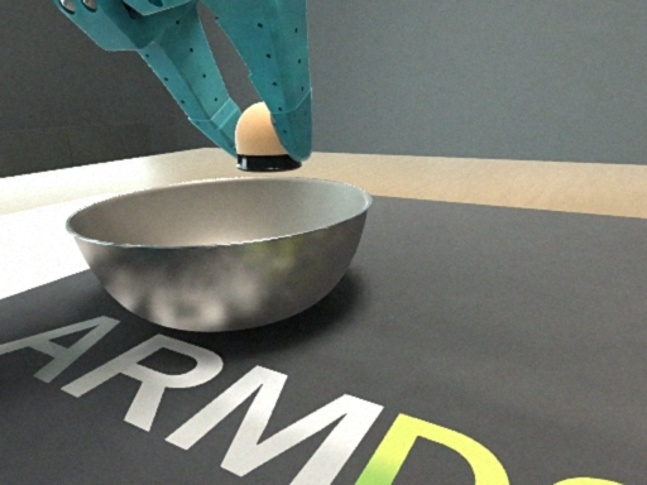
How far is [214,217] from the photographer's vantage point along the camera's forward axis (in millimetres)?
248

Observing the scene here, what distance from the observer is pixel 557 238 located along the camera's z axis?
0.270m

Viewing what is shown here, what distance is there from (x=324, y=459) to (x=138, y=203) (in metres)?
0.161

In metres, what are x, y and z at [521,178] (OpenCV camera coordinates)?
(0.198, -0.064, 0.461)

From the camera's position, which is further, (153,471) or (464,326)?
(464,326)

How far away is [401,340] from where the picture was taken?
0.165 meters

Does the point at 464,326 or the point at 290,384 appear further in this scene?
the point at 464,326

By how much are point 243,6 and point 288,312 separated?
9.9cm

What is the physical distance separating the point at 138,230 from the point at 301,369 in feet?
0.391

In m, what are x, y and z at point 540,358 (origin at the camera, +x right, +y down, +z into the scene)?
(0.071, 0.038, 0.151)

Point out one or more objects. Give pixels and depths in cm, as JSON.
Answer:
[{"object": "metal bowl", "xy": [263, 225], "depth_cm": 25.0}, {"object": "light orange ball", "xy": [267, 147], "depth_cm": 17.0}]

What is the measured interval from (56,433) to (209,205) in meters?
0.143

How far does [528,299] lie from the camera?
19.3 cm

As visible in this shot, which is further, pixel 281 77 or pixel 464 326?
pixel 464 326

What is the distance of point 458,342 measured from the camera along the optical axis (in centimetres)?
16.2

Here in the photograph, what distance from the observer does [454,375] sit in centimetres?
14.4

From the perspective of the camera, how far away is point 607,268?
0.732ft

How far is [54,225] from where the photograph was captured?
34.9cm
